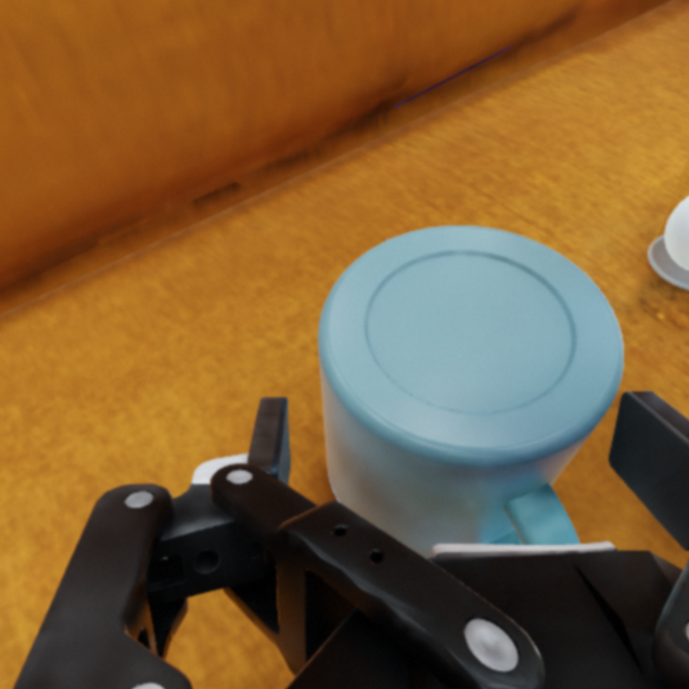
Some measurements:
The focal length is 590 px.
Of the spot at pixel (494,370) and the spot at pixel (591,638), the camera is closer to the spot at pixel (591,638).
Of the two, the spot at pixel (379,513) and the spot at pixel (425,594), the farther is the spot at pixel (379,513).
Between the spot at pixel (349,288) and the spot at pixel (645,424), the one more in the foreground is the spot at pixel (645,424).
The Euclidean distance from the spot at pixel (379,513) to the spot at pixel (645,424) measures 8.1 centimeters.
